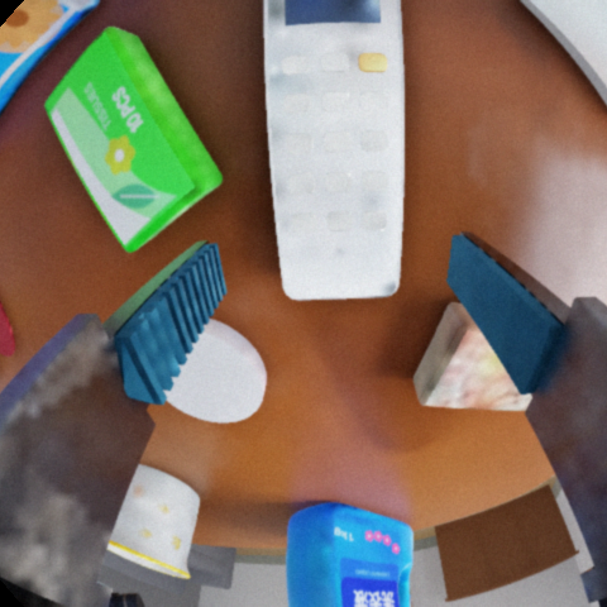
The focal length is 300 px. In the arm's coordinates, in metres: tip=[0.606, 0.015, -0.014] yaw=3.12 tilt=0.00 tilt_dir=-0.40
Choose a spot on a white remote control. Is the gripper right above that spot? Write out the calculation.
White remote control: pixel (319, 187)
Spot straight below the gripper: (334, 239)
Gap right in the picture ≈ -0.004 m
Gap up in the picture ≈ 0.018 m
Picture right, in the arm's axes = (cos(yaw), sin(yaw)) = (cos(3.12), sin(3.12)) = (-1.000, 0.022)
Picture up, in the arm's axes = (-sin(yaw), cos(yaw)) = (-0.022, -1.000)
Move = gap right * picture right + gap up * picture up = -0.004 * (-1.000, 0.022) + 0.018 * (-0.022, -1.000) = (0.004, -0.018) m
Target = tip + move = (0.606, 0.015) + (0.004, -0.018) = (0.610, -0.003) m
Length of the move = sqrt(0.004^2 + (-0.018)^2) = 0.018 m
Lined up (within 0.02 m)? 0.018 < 0.02, so yes
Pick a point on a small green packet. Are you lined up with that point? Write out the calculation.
Small green packet: pixel (153, 147)
Spot straight below the gripper: (334, 239)
Gap right in the picture ≈ -0.059 m
Gap up in the picture ≈ 0.040 m
Picture right, in the arm's axes = (cos(yaw), sin(yaw)) = (cos(3.12), sin(3.12)) = (-1.000, 0.022)
Picture up, in the arm's axes = (-sin(yaw), cos(yaw)) = (-0.022, -1.000)
Move = gap right * picture right + gap up * picture up = -0.059 * (-1.000, 0.022) + 0.040 * (-0.022, -1.000) = (0.058, -0.041) m
Target = tip + move = (0.606, 0.015) + (0.058, -0.041) = (0.664, -0.026) m
Length of the move = sqrt(0.058^2 + (-0.041)^2) = 0.071 m
Lined up (within 0.02 m)? 0.071 >= 0.02, so no
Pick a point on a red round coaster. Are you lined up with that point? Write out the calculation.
Red round coaster: pixel (1, 337)
Spot straight below the gripper: (334, 239)
Gap right in the picture ≈ -0.291 m
Gap up in the picture ≈ -0.056 m
Picture right, in the arm's axes = (cos(yaw), sin(yaw)) = (cos(3.12), sin(3.12)) = (-1.000, 0.022)
Picture up, in the arm's axes = (-sin(yaw), cos(yaw)) = (-0.022, -1.000)
Move = gap right * picture right + gap up * picture up = -0.291 * (-1.000, 0.022) + (-0.056) * (-0.022, -1.000) = (0.292, 0.050) m
Target = tip + move = (0.606, 0.015) + (0.292, 0.050) = (0.898, 0.065) m
Length of the move = sqrt(0.292^2 + 0.050^2) = 0.296 m
Lined up (within 0.02 m)? 0.296 >= 0.02, so no
